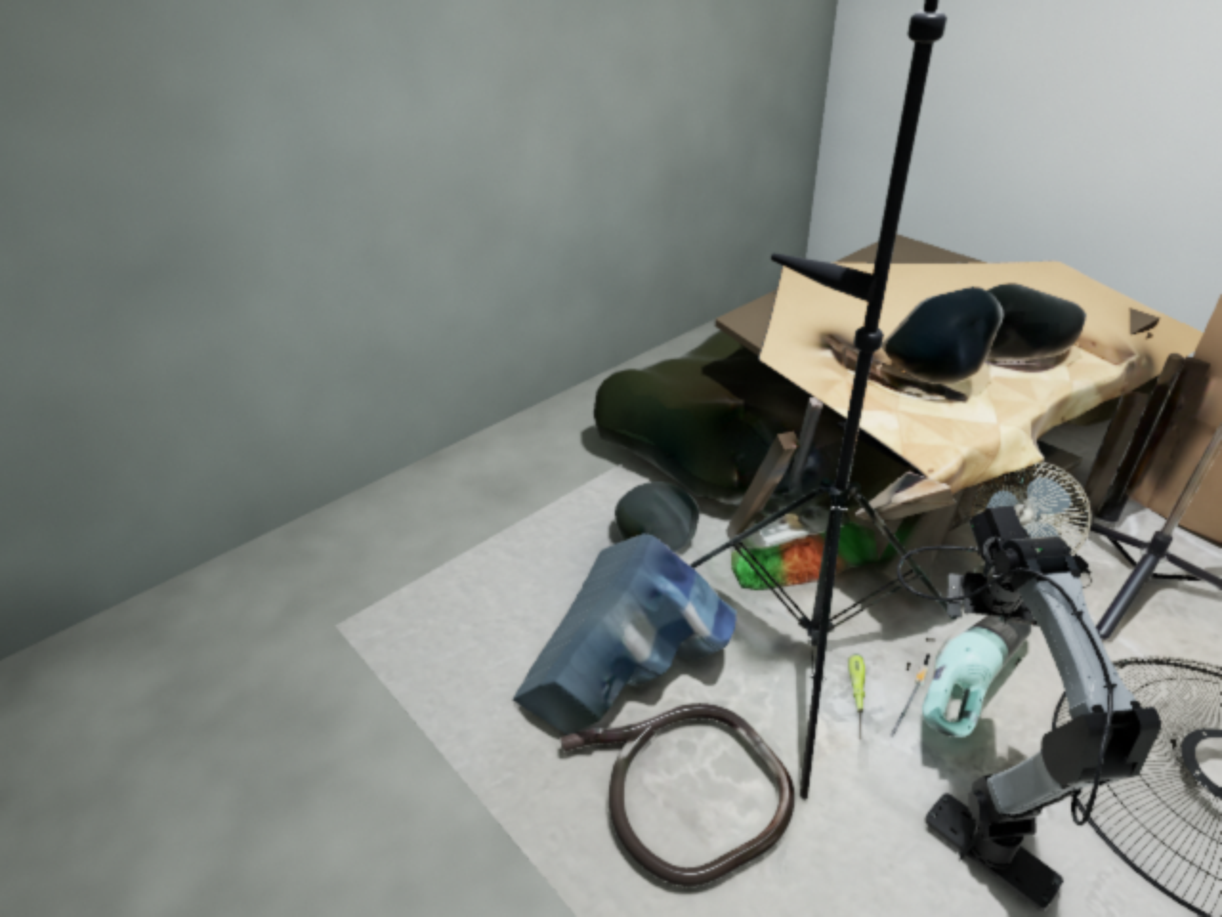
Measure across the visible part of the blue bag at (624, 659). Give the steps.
Real size ≈ 37.7 cm
Edges: (581, 729), (685, 563)
Size in the image = √((685 - 581)² + (729 - 563)²) = 196 px
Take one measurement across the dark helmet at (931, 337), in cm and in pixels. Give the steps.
Real size ≈ 16.9 cm
Edges: (907, 315), (974, 376)
Size in the image = √((974 - 907)² + (376 - 315)²) = 91 px
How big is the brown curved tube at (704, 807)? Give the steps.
Real size ≈ 29.6 cm
Edges: (647, 716), (741, 865)
Size in the image = √((741 - 647)² + (865 - 716)²) = 176 px
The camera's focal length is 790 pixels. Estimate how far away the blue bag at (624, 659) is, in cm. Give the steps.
Depth = focal length · real size / size in the image = 790 · 37.7 / 196 = 152.0 cm
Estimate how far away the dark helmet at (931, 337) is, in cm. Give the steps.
Depth = focal length · real size / size in the image = 790 · 16.9 / 91 = 146.7 cm
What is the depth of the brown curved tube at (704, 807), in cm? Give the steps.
Depth = focal length · real size / size in the image = 790 · 29.6 / 176 = 132.9 cm
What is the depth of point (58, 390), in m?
1.519
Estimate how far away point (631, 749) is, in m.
1.420
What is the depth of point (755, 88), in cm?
246.6
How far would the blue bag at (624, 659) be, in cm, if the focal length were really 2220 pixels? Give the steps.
Depth = focal length · real size / size in the image = 2220 · 37.7 / 196 = 427.0 cm
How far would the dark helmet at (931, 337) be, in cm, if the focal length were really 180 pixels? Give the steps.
Depth = focal length · real size / size in the image = 180 · 16.9 / 91 = 33.4 cm
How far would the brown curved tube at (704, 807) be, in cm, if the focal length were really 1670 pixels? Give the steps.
Depth = focal length · real size / size in the image = 1670 · 29.6 / 176 = 280.9 cm
